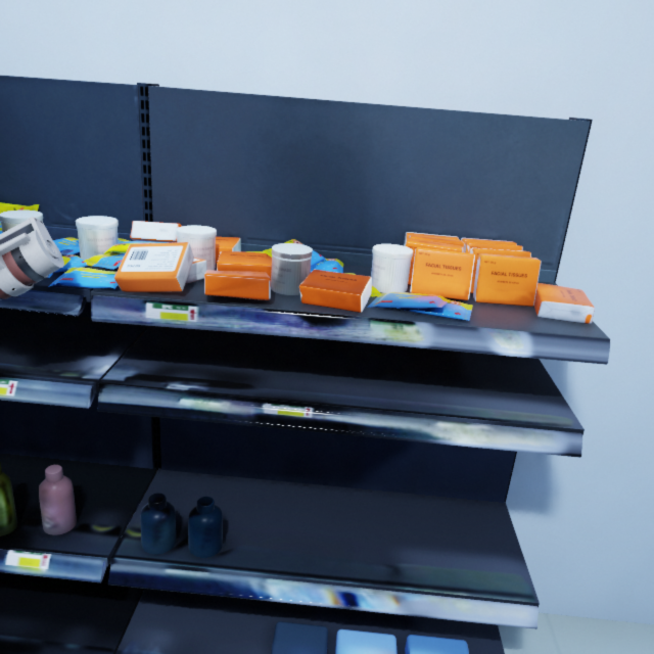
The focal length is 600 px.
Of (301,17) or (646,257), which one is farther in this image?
(646,257)

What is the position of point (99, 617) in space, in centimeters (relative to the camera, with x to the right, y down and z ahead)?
(-53.9, 68.9, 141.7)

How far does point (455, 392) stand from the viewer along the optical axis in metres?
1.169

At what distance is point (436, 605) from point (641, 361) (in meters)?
0.734

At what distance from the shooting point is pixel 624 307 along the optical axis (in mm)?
1362

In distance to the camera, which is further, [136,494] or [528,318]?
[136,494]

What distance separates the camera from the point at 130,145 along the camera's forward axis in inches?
48.68

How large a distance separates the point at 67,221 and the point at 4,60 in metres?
0.347

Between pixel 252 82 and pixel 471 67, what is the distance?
444 millimetres

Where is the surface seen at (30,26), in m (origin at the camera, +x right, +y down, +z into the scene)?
(-0.606, -0.614, 1.220)

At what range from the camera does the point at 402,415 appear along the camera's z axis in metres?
1.085

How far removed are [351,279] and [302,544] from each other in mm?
627

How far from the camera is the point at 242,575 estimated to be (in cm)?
123.7

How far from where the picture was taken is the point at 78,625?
1.392 metres

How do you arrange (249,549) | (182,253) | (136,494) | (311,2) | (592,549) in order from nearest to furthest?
(182,253) → (311,2) → (249,549) → (136,494) → (592,549)

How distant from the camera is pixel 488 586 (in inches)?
49.13

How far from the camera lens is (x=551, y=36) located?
1170 millimetres

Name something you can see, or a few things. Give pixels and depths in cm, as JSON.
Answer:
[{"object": "upright tissue pack", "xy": [434, 267], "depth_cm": 111.6}, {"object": "bottle", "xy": [60, 516], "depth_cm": 127.5}, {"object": "white swab tub", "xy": [110, 224], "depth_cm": 115.7}, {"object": "orange tissue pack", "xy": [226, 287], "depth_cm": 100.2}]
